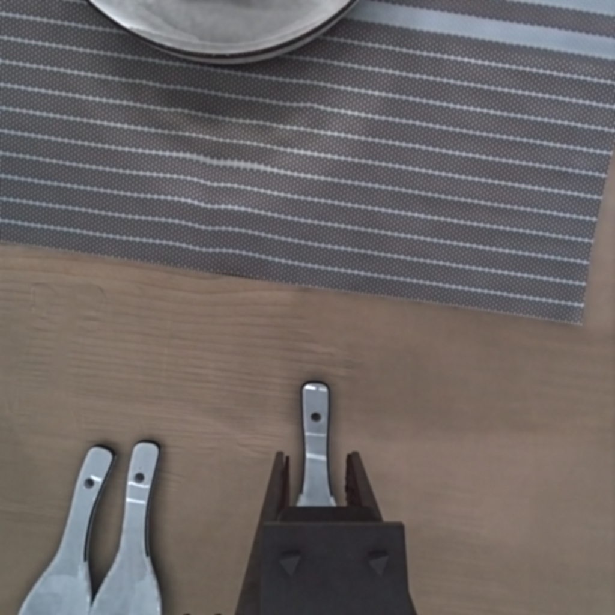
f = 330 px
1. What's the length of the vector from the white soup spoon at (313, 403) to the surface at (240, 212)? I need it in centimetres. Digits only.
12.0
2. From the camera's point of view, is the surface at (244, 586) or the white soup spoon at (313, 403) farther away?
white soup spoon at (313, 403)
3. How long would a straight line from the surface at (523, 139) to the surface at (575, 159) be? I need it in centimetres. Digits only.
3.2
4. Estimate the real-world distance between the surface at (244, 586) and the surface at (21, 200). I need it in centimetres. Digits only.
22.8
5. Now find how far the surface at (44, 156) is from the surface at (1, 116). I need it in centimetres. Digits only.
3.2
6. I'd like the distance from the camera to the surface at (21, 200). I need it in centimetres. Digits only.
19.3
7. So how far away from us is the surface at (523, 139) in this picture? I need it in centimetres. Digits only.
19.0
